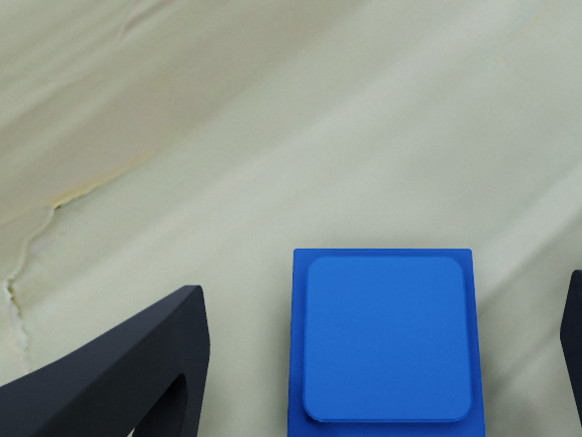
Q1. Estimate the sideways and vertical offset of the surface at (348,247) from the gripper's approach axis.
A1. 0.6 centimetres to the left, 1.6 centimetres down

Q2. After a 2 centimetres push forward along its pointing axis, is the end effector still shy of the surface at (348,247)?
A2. Yes

